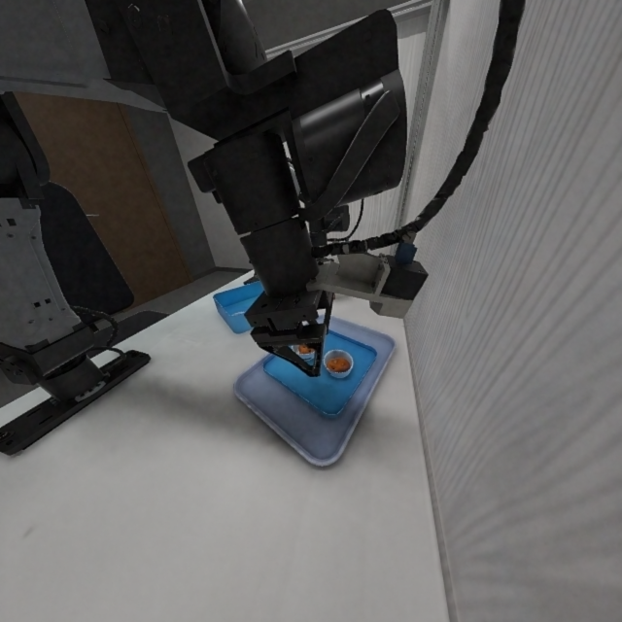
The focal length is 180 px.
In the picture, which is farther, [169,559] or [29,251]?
[29,251]

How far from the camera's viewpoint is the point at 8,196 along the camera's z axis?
0.593 ft

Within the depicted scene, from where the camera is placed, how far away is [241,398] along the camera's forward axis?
1.025 ft

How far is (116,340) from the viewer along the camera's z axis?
34.68 inches

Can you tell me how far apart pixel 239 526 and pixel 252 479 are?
0.039 m

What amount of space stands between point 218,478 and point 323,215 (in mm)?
325

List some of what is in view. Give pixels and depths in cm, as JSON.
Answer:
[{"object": "purple tray", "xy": [312, 444], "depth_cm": 25.7}]

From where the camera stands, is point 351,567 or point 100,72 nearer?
point 100,72

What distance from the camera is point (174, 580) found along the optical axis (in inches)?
6.69

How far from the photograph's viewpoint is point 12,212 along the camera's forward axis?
0.607 ft

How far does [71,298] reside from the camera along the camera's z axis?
88.6cm

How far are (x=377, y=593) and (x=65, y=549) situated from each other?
31.3 cm

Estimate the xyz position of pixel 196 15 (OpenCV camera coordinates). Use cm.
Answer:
(-4.8, -12.5, 7.7)

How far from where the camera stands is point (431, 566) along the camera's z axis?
0.559ft

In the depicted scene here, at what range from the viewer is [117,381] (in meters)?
0.362

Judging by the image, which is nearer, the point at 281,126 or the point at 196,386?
the point at 281,126

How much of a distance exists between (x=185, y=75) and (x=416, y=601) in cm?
39.5

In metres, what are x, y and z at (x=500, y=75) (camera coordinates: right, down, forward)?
(0.104, -0.130, 0.101)
